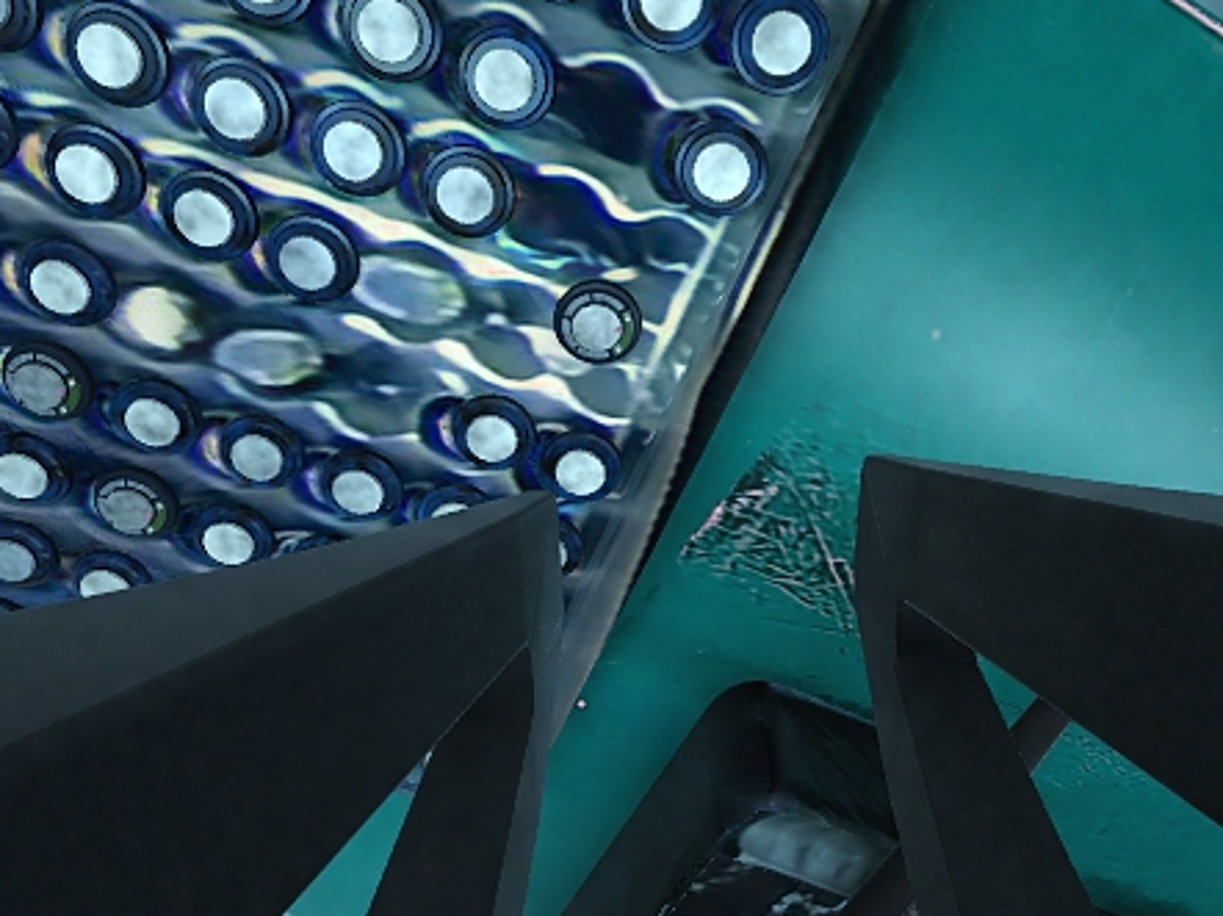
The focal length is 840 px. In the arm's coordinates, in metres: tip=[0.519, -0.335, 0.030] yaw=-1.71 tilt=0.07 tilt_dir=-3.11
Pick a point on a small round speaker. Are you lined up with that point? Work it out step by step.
Small round speaker: at (587, 316)
Spot straight below the gripper: (691, 281)
Offset right in the image ≈ -0.018 m
Offset up in the image ≈ -0.006 m
Image right, in the arm's axes = (cos(yaw), sin(yaw)) = (cos(-1.71), sin(-1.71)) = (-0.139, -0.990)
Image up, in the arm's axes = (-sin(yaw), cos(yaw)) = (0.990, -0.139)
Move = offset right × image right + offset up × image up = -0.018 × (-0.139, -0.990) + (-0.006) × (0.990, -0.139) = (-0.003, 0.019) m
New position = tip + move = (0.519, -0.335) + (-0.003, 0.019) = (0.516, -0.316) m
Distance to move = √((-0.003)² + 0.019²) = 0.019 m
Lined up (within 0.02 m)? 0.019 < 0.02, so yes
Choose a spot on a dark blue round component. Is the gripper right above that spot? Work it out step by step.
Dark blue round component: at (59, 272)
Spot straight below the gripper: (691, 281)
Offset right in the image ≈ -0.109 m
Offset up in the image ≈ 0.003 m
Image right, in the arm's axes = (cos(yaw), sin(yaw)) = (cos(-1.71), sin(-1.71)) = (-0.139, -0.990)
Image up, in the arm's axes = (-sin(yaw), cos(yaw)) = (0.990, -0.139)
Move = offset right × image right + offset up × image up = -0.109 × (-0.139, -0.990) + 0.003 × (0.990, -0.139) = (0.018, 0.107) m
New position = tip + move = (0.519, -0.335) + (0.018, 0.107) = (0.537, -0.228) m
Distance to move = √(0.018² + 0.107²) = 0.109 m
Lined up (within 0.02 m)? 0.109 ≥ 0.02, so no
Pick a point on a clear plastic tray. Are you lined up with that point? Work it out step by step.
Clear plastic tray: at (314, 363)
Spot straight below the gripper: (691, 281)
Offset right in the image ≈ -0.070 m
Offset up in the image ≈ -0.016 m
Image right, in the arm's axes = (cos(yaw), sin(yaw)) = (cos(-1.71), sin(-1.71)) = (-0.139, -0.990)
Image up, in the arm's axes = (-sin(yaw), cos(yaw)) = (0.990, -0.139)
Move = offset right × image right + offset up × image up = -0.070 × (-0.139, -0.990) + (-0.016) × (0.990, -0.139) = (-0.006, 0.072) m
New position = tip + move = (0.519, -0.335) + (-0.006, 0.072) = (0.513, -0.263) m
Distance to move = √((-0.006)² + 0.072²) = 0.072 m
Lined up (within 0.02 m)? 0.072 ≥ 0.02, so no
